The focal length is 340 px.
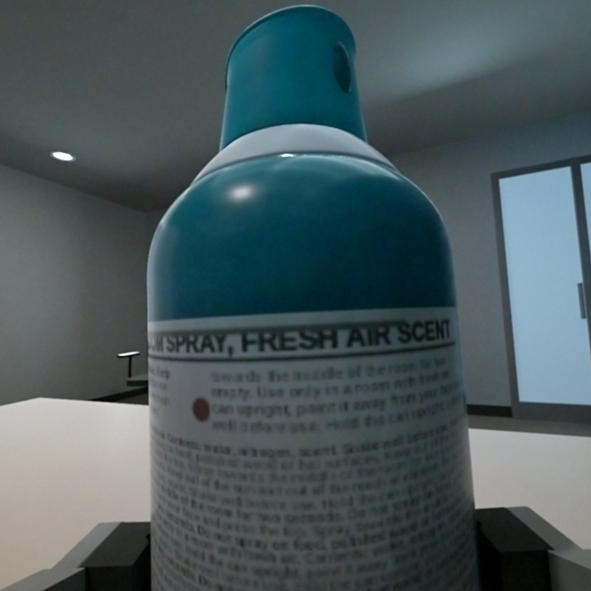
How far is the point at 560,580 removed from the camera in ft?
0.187

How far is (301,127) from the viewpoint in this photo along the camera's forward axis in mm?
61

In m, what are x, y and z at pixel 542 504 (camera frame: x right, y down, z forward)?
(0.216, 0.182, 0.295)

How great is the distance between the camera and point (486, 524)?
0.221 feet

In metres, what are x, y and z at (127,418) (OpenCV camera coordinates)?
(-0.317, 0.232, 0.642)

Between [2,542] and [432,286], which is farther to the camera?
[2,542]

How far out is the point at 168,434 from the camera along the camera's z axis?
53mm

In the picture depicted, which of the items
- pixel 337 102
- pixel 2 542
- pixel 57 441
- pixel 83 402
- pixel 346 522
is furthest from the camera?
pixel 83 402

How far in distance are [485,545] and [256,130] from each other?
9.0cm

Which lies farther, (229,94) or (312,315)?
(229,94)

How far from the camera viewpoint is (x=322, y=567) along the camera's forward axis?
1.69 inches

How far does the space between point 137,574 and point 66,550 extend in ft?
0.939

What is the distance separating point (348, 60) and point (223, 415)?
72 millimetres

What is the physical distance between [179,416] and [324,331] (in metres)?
0.026

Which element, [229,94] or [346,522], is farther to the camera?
[229,94]

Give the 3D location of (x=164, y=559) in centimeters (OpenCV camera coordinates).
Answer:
(-2.0, 4.1, 5.3)

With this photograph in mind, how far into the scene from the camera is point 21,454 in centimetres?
47.3

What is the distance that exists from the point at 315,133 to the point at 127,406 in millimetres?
815

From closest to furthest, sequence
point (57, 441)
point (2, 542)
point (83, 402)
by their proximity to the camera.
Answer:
point (2, 542)
point (57, 441)
point (83, 402)

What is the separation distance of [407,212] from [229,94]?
4.9 cm

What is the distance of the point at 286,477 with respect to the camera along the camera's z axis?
0.044 metres

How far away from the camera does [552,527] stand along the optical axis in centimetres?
6.5

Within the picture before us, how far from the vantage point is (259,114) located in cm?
6.5
